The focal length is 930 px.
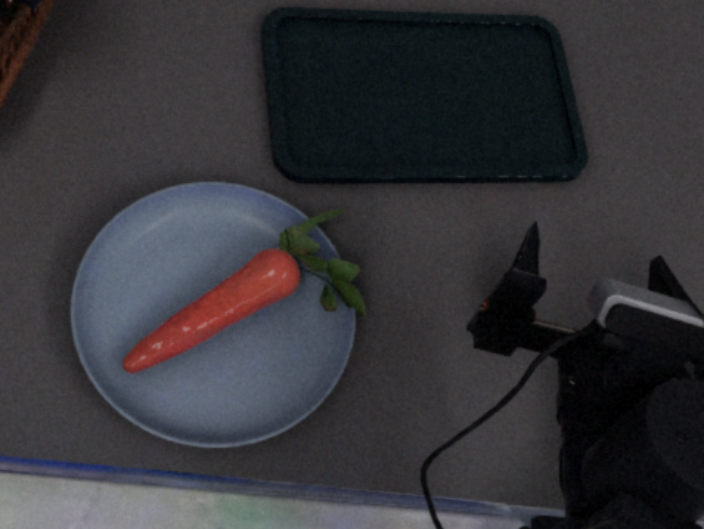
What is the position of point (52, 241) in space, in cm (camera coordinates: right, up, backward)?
(-21.8, 1.7, -67.1)

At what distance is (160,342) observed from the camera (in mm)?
626

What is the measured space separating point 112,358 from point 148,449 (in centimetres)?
6.8

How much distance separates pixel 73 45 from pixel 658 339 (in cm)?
50.5

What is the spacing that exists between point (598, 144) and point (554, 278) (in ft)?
0.459

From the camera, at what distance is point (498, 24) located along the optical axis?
82.7cm

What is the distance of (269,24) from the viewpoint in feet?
2.540

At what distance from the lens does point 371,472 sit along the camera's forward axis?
2.142 ft

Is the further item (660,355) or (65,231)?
(65,231)

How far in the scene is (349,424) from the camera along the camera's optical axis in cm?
66.3

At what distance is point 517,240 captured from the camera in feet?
2.470

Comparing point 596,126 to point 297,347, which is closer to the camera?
point 297,347

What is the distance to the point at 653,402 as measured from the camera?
1.480 ft

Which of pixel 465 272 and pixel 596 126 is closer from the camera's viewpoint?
pixel 465 272

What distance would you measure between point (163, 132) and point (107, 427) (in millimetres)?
236

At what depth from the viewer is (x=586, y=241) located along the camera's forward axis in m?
0.766

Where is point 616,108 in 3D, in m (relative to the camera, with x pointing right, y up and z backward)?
(0.233, 0.137, -0.827)
